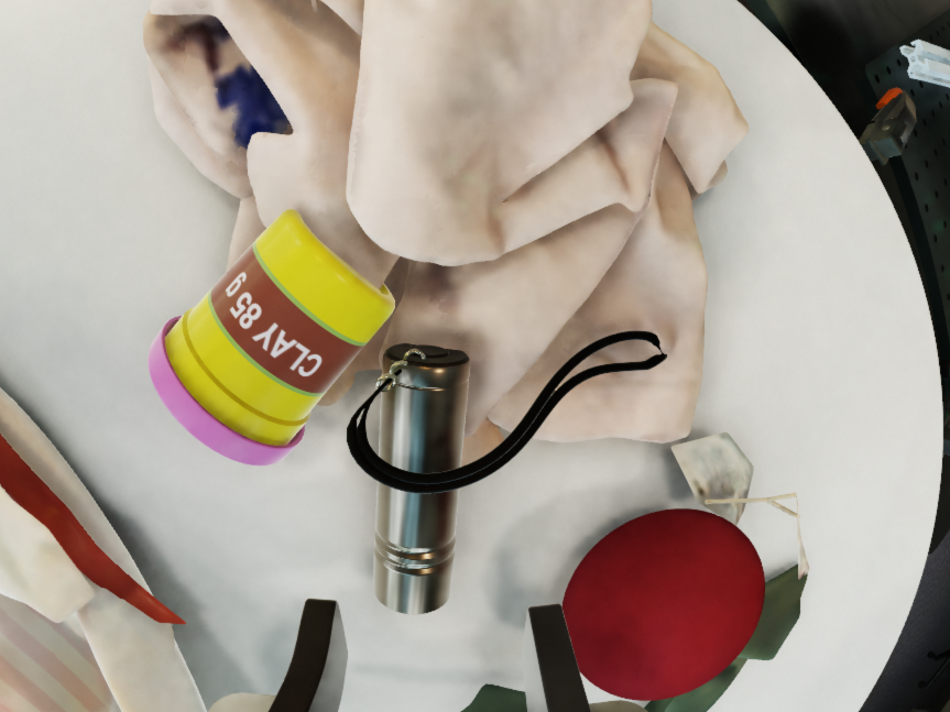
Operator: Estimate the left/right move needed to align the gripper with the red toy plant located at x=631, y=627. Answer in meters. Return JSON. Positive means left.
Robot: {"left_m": -0.056}
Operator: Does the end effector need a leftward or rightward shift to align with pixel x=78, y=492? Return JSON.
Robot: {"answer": "left"}
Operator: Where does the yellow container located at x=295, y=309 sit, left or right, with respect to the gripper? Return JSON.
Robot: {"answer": "left"}
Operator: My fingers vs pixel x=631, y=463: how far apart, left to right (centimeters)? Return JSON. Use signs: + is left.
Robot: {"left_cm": -7.4}
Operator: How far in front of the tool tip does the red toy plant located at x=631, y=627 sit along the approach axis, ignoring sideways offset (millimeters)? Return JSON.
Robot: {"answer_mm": 17}
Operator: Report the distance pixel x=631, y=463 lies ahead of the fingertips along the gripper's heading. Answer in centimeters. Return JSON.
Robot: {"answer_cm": 8.4}
